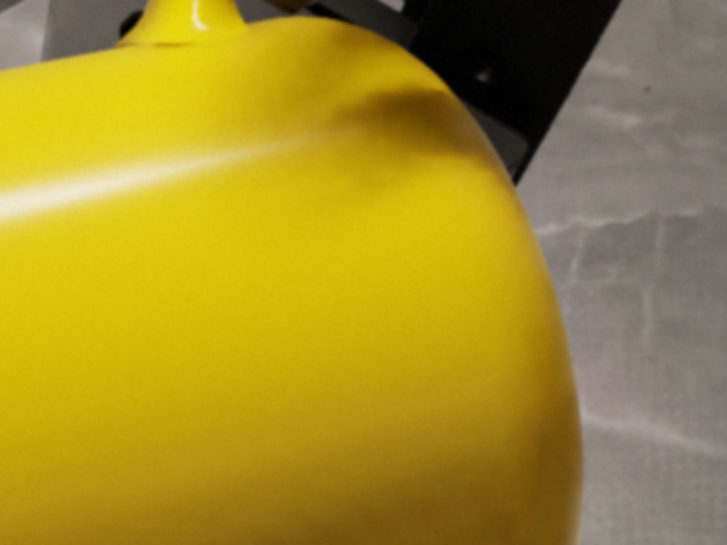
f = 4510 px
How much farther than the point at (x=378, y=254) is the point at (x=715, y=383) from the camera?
Around 43.2 centimeters

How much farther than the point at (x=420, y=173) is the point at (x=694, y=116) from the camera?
Around 46.7 centimeters

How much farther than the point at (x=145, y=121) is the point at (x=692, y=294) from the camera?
Around 44.0 centimeters

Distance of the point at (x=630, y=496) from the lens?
Around 87.7 centimeters

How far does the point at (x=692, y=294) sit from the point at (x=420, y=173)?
Around 44.3 centimeters

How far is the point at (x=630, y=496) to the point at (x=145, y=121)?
Around 41.7 centimeters

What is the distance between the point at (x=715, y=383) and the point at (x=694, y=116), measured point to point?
Around 6.8 centimeters

